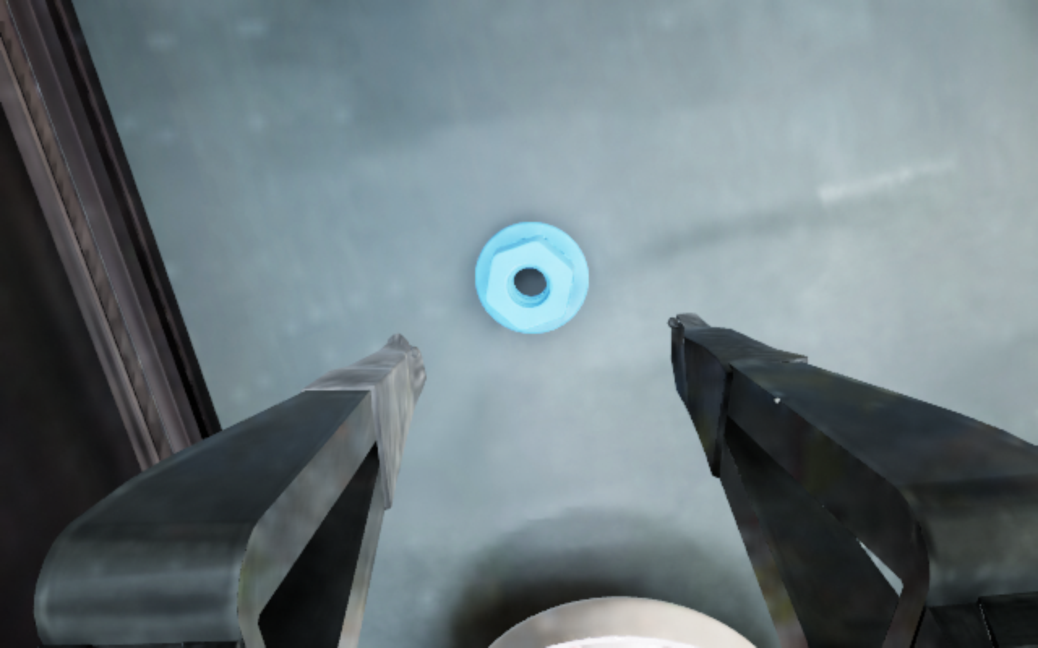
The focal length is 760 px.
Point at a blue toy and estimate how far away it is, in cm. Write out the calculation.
Position in the image: (501, 256)
Edge pixels: (475, 277), (588, 277)
Size in the image = 588 - 475 = 113 px
Real size ≈ 3.4 cm
Distance from the camera = focal length * real size / size in the image = 760 * 3.4 / 113 = 22.9 cm
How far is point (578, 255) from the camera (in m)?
0.229
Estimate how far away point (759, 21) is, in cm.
21.1
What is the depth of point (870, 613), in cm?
10.6
